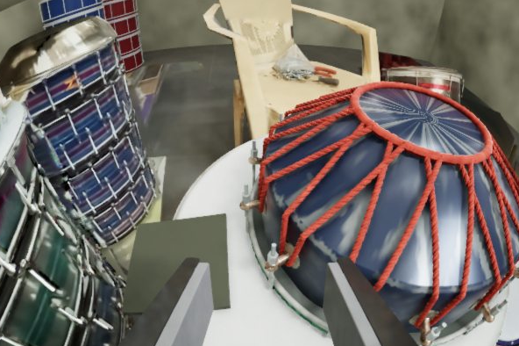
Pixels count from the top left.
Left of the end effector or right of it, where's the blue drum at <428, 239>? Use a full sentence.
Measured against the claw, the blue drum at <428, 239> lies right.
how far is the blue drum at <428, 239> in front of gripper along the direction its pointing
Use a full sentence.
The gripper's remaining advance to be level with the blue drum at <428, 239> is 113 millimeters.
For the next grasp on the spot at <134, 267>, shift left or shift right? Use a full sentence.
The lateral correction needed for the spot at <134, 267> is to the left.
Need depth of the spot at <134, 267> from the camera. Use a full sentence.
The z-distance from the camera to the spot at <134, 267> is 310 millimeters.
what sideways move puts the gripper in line with the spot at <12, 205>? Use a full sentence.
The left/right displacement of the spot at <12, 205> relative to the tool tip is 312 millimeters left.
